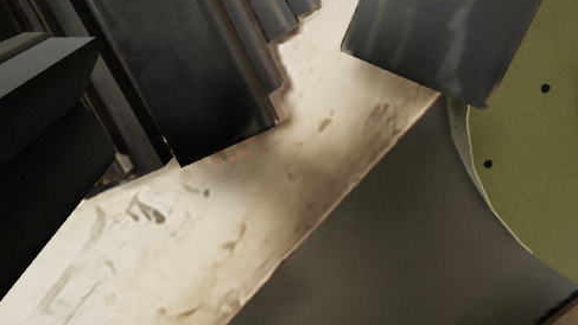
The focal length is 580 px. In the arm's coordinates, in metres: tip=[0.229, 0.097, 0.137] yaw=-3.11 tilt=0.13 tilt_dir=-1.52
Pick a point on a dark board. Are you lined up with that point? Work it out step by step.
Dark board: pixel (185, 71)
Where the gripper would land: (339, 6)
Offset right in the image ≈ -0.066 m
Offset up in the image ≈ -0.023 m
Image right, in the arm's axes = (cos(yaw), sin(yaw)) = (cos(-3.11), sin(-3.11)) = (-1.000, -0.032)
Image up, in the arm's axes = (-sin(yaw), cos(yaw)) = (0.032, -1.000)
Move = offset right · image right + offset up · image up = -0.066 · (-1.000, -0.032) + (-0.023) · (0.032, -1.000) = (0.065, 0.025) m
Goal = tip + move = (0.229, 0.097) + (0.065, 0.025) = (0.294, 0.122) m
Length of the move = √(0.065² + 0.025²) = 0.070 m
Lined up (within 0.02 m)? 0.070 ≥ 0.02, so no
